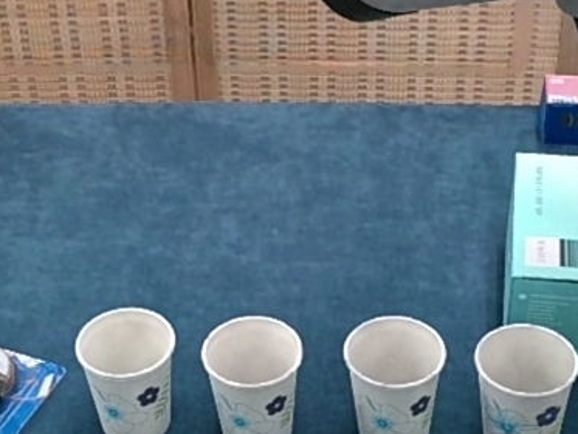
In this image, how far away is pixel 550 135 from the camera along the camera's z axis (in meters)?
1.304

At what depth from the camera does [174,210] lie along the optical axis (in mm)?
1239

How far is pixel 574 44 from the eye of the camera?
171.5 cm

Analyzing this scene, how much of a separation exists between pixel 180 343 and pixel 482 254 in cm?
28.0

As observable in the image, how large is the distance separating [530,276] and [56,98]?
98.1 cm

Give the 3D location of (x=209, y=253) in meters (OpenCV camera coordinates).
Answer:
(-0.070, 0.032, 1.185)

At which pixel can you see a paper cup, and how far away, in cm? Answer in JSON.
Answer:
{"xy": [512, 366], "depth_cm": 99.5}

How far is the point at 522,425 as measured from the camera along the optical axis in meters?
0.947

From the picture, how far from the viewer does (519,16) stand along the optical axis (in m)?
1.701

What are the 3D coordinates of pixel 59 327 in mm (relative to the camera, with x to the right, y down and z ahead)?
(-190, 92, 1110)

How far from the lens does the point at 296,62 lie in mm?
1771

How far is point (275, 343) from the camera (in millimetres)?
993

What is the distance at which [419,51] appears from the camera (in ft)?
5.724
